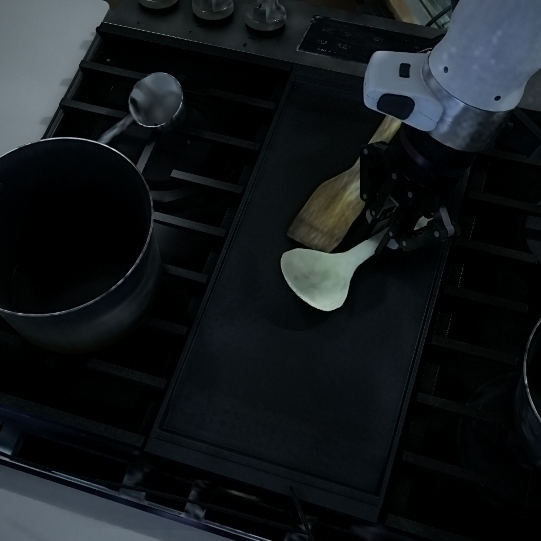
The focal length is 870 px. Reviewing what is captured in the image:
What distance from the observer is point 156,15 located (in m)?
1.133

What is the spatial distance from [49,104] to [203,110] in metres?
0.190

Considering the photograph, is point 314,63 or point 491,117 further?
point 314,63

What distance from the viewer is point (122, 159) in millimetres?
847

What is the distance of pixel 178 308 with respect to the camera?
96.7 cm

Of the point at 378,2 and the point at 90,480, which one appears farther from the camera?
the point at 378,2

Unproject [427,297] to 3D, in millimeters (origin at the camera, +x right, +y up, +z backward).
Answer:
(162, -28, -904)

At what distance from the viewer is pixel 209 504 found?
0.821 m

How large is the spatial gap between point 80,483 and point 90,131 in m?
0.453

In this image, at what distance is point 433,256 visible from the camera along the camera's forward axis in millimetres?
925

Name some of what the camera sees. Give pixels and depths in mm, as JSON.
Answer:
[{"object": "large dark pot", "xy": [90, 260], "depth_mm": 939}, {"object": "wooden spatula", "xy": [327, 223], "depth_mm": 940}, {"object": "range knob", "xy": [258, 20], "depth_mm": 1092}, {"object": "stove grate", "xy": [497, 156], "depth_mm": 968}, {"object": "silver measuring cup", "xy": [158, 101], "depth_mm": 1025}, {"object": "white spoon", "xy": [319, 289], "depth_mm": 910}]

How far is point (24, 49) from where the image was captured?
1.123 m

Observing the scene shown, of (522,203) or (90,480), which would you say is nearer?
(90,480)

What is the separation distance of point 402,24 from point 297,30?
137mm

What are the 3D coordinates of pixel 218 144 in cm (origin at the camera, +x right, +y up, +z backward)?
(-6.0, 14.6, -101.1)

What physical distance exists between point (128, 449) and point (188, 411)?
0.068m

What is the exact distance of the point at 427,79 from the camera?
2.454 ft

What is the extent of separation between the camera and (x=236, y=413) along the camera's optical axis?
0.859m
